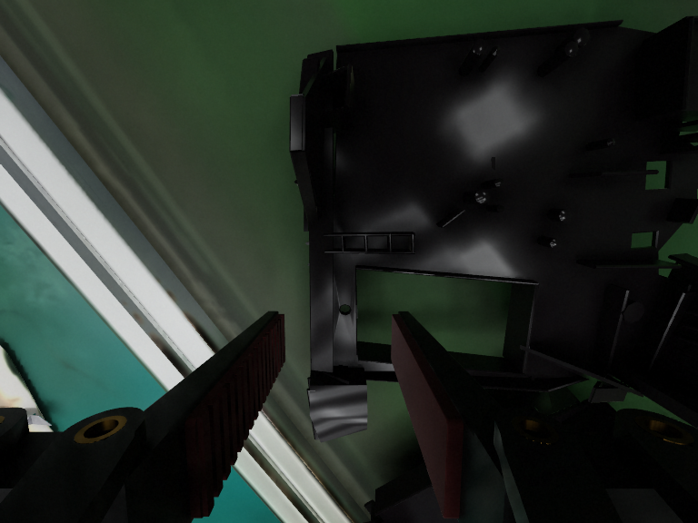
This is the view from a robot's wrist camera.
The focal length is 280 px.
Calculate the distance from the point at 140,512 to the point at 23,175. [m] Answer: 0.208 m
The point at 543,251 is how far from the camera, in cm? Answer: 11.7 cm
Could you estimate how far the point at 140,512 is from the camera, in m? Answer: 0.041 m
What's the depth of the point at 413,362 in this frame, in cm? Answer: 8.0 cm
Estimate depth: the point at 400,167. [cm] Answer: 11.9 cm
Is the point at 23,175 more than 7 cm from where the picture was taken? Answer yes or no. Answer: yes
